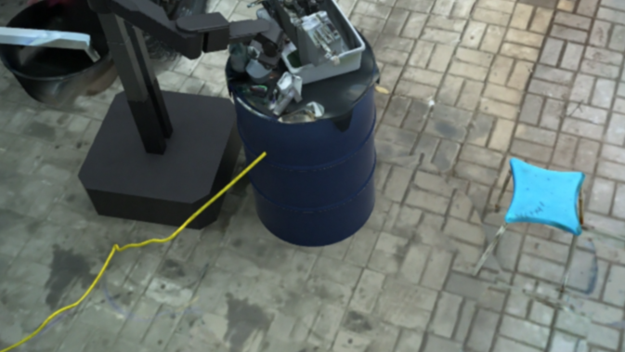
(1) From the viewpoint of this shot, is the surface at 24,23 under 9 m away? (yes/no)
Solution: Yes.
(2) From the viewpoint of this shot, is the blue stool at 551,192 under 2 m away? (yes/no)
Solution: No.
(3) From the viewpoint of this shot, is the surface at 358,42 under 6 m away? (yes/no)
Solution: Yes.
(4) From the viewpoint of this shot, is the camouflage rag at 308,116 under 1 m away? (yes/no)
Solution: No.
